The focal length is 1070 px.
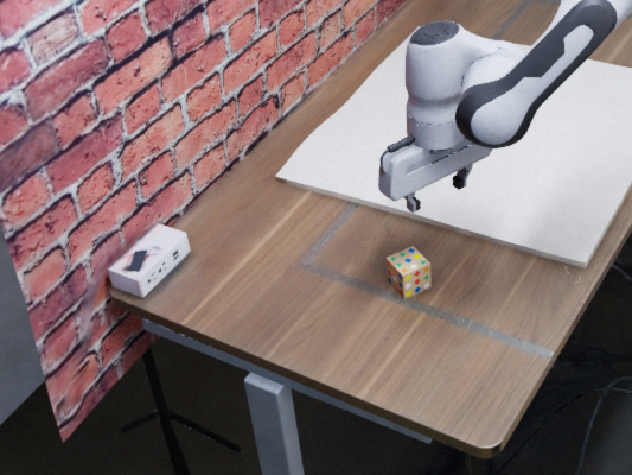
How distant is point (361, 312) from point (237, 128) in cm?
51.4

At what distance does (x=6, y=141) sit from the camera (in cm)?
157.8

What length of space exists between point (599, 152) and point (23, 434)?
5.398ft

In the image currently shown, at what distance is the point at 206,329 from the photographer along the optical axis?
176.6cm

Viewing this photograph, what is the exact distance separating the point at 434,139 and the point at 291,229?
45.0cm

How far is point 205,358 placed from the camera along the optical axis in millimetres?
2924

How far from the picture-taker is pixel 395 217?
194.3cm

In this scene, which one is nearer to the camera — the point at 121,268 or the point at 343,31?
the point at 121,268

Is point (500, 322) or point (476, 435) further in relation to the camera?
point (500, 322)

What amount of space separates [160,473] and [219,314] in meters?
0.98

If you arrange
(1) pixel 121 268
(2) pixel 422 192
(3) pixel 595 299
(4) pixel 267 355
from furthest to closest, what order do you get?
(3) pixel 595 299
(2) pixel 422 192
(1) pixel 121 268
(4) pixel 267 355

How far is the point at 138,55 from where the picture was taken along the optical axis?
176.8cm

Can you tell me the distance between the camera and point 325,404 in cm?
276.0

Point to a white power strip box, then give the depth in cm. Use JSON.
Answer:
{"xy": [132, 270], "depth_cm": 182.4}

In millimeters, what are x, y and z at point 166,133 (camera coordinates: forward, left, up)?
(1898, 266, 185)

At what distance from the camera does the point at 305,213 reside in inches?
77.84

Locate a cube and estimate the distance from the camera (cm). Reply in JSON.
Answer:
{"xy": [408, 280], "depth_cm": 175.7}

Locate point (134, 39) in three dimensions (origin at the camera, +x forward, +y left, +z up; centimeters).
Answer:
(175.2, 29.8, 32.5)

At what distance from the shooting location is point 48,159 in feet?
5.45
